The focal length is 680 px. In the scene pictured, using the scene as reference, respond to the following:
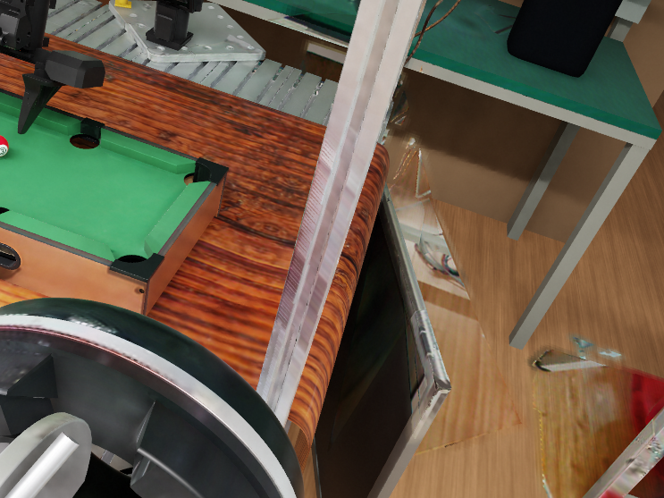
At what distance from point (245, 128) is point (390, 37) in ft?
2.393

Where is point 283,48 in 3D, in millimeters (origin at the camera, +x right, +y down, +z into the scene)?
(-162, -673, 2275)

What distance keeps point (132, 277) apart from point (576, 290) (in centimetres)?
191.8

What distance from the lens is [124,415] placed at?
0.348 meters

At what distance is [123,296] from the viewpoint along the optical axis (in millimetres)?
668

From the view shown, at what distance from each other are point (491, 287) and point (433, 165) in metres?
0.511

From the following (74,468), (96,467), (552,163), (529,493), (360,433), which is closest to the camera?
(74,468)

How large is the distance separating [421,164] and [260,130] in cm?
142.9

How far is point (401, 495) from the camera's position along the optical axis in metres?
1.484

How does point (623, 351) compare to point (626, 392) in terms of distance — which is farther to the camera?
point (623, 351)

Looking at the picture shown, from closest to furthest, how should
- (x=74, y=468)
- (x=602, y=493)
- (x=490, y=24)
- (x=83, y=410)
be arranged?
(x=74, y=468)
(x=83, y=410)
(x=602, y=493)
(x=490, y=24)

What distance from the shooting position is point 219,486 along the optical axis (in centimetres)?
32.9

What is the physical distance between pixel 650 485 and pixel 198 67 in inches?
57.65

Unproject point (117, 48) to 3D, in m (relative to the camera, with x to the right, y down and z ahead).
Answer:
(-0.366, -0.342, 1.153)

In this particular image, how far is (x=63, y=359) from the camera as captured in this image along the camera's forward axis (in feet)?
1.103

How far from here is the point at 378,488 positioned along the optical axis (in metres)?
1.012

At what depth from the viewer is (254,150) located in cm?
101.3

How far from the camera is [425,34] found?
1.605 m

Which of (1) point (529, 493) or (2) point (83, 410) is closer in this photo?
(2) point (83, 410)

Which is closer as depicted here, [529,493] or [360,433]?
[360,433]

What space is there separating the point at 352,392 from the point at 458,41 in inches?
35.65

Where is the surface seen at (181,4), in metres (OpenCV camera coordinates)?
(-0.252, -0.411, 1.133)

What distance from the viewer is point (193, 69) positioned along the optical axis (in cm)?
116.7
